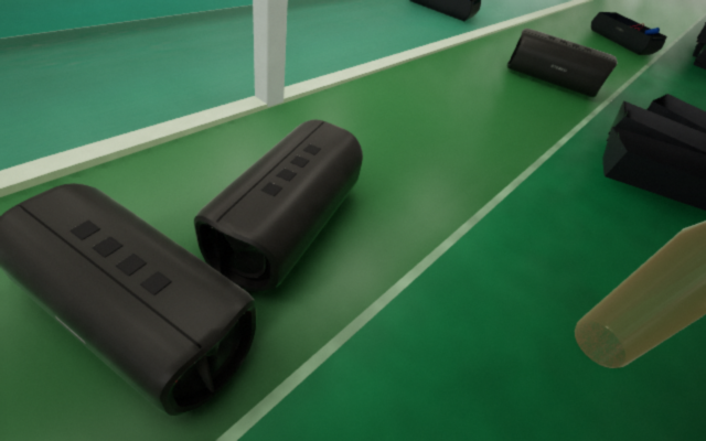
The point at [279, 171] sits 439 millimeters from the camera.
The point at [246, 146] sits 614 millimeters from the camera.
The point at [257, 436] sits 332 millimeters from the camera.
